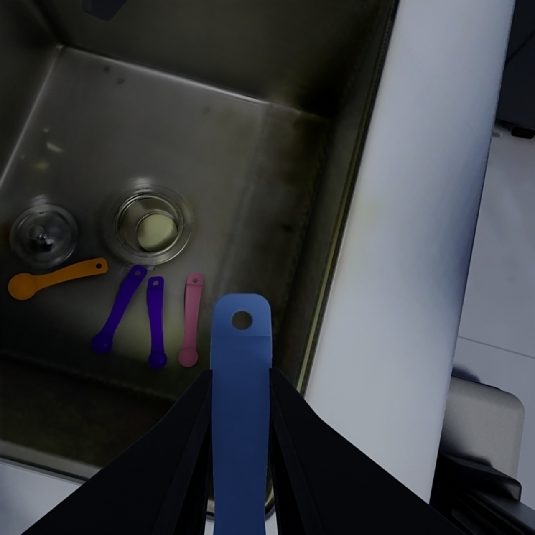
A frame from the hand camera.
Does the TCP fall short of the purple measuring spoon near (155,321) after 10 cm along its heading? -> yes
distance from fingertips to the orange measuring spoon near (22,287)? Answer in a sentence. -> I estimate 40.1 cm.
quick check: the pink measuring spoon near (191,301) left or right of the tool tip
Tell me briefly. -> Left, judging by the image.
Should you shift left or right to be lined up with the steel sink strainer near (54,230)? Answer in a sentence. -> I'm going with left.
do i go right to grab the purple measuring spoon near (155,321)? -> no
Compute the distance along the gripper's forward axis from the finger tips to the pink measuring spoon near (191,301). Tell me briefly. -> Approximately 29.0 cm.
What is the distance between the camera and the steel sink strainer near (54,230)? Tell me briefly. -> Depth: 43.5 cm.
